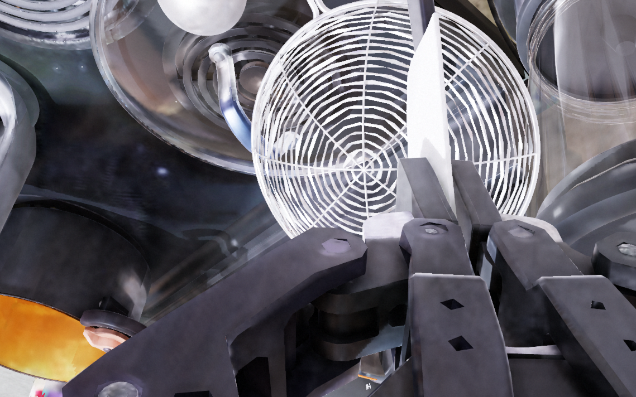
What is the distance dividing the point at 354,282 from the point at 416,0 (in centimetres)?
10.3

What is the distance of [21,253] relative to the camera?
74.4cm

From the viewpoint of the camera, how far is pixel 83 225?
2.584 feet

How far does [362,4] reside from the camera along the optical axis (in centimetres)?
33.5

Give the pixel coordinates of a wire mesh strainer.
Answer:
(275, 69)

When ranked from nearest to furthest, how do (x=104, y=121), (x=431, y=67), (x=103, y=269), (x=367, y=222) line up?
1. (x=367, y=222)
2. (x=431, y=67)
3. (x=104, y=121)
4. (x=103, y=269)

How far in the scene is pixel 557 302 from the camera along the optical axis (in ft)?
0.323

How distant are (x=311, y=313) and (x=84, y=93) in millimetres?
593

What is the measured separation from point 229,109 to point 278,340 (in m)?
0.431

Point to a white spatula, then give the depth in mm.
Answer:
(428, 122), 167 mm

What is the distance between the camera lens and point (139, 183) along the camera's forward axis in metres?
0.766

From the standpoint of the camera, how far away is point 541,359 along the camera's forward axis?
0.317ft

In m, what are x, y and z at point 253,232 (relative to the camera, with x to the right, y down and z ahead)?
(-0.078, 0.041, 0.799)

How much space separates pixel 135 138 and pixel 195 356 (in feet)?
2.122

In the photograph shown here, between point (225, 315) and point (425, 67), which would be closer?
point (225, 315)

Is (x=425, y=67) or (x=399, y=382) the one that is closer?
(x=399, y=382)

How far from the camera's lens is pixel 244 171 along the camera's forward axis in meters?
0.691

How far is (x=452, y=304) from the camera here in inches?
3.82

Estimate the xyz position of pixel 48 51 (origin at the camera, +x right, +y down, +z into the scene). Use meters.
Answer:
(-0.254, -0.139, 0.622)
